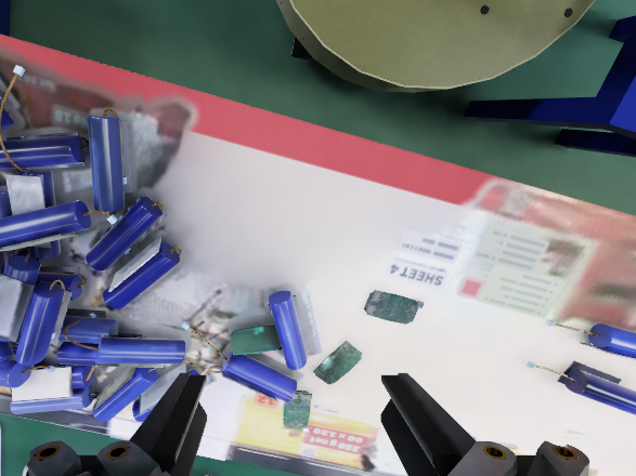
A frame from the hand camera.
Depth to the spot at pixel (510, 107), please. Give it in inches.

approx. 33.0 inches

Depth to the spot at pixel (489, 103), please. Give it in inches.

approx. 36.2 inches

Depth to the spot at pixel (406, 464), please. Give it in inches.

approx. 5.5 inches

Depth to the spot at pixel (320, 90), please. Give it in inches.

approx. 37.2 inches

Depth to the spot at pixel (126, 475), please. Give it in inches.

approx. 3.6 inches

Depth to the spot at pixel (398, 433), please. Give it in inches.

approx. 6.1 inches

